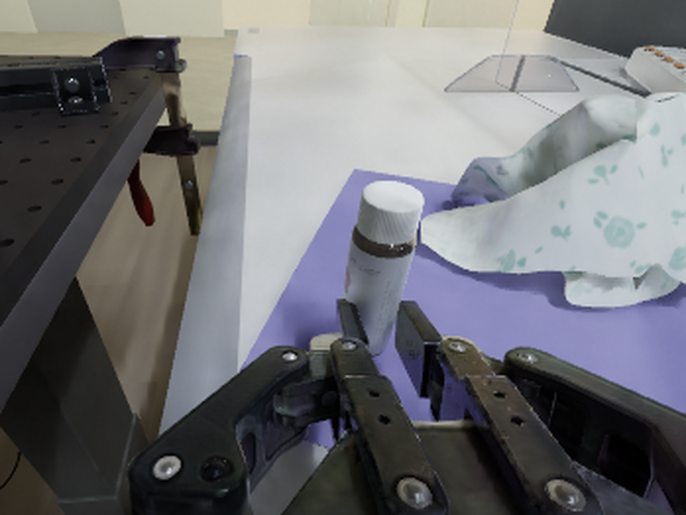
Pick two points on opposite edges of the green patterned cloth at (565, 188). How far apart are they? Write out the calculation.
True span ≈ 11.5 cm
Endpoints: (558, 118), (578, 304)
Span in pixels = √((578 - 558)² + (304 - 118)²) = 187 px
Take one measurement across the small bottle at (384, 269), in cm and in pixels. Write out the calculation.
True span ≈ 2.2 cm
Endpoints: (348, 260), (407, 275)
Span in pixels = √((407 - 348)² + (275 - 260)²) = 61 px
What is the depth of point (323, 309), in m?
0.22
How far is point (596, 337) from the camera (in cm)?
20.8
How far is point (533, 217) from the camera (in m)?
0.22
